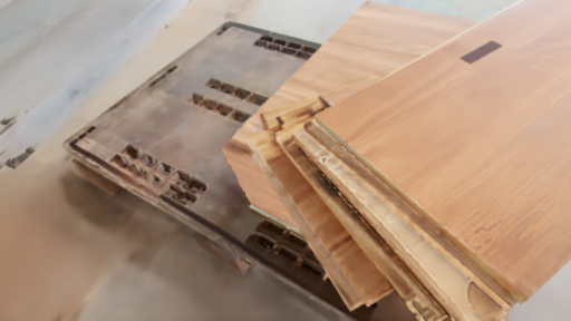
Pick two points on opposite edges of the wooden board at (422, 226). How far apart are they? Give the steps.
True span ≈ 33.3 cm
Endpoints: (306, 121), (511, 307)
Apparent span = √((511 − 306)² + (307 − 121)²) = 277 px
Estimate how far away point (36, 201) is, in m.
1.128
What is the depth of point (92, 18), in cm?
194.3
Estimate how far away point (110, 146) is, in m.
1.060
